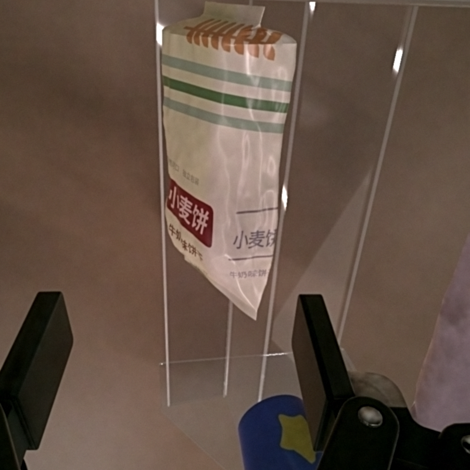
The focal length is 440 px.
the white snack package at (228, 168) offset from the gripper tips along pointing direction ... 8 cm
the surface at (112, 300) offset from the gripper tips along pointing direction ... 18 cm
the surface at (155, 69) offset from the gripper tips along pointing direction ... 21 cm
sideways alignment to the white snack package at (228, 168) ... right: 2 cm
